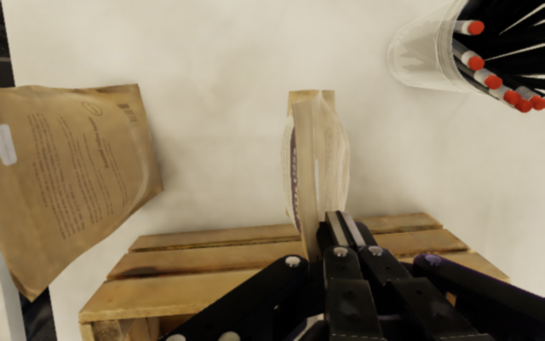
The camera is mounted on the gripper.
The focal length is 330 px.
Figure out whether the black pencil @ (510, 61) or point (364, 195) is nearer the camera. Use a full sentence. Comparing point (364, 195) and the black pencil @ (510, 61), the smaller distance from the camera belongs to the black pencil @ (510, 61).
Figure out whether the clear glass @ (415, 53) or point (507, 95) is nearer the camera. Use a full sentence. Comparing point (507, 95) and the clear glass @ (415, 53), the smaller distance from the camera belongs to point (507, 95).
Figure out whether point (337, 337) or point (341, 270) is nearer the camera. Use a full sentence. Comparing point (341, 270) and point (337, 337), the smaller distance from the camera belongs to point (337, 337).
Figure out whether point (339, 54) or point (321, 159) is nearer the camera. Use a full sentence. Comparing point (321, 159) and point (339, 54), the smaller distance from the camera belongs to point (321, 159).
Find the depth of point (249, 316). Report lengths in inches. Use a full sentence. In camera coordinates, point (249, 316) has a depth of 3.6 inches.
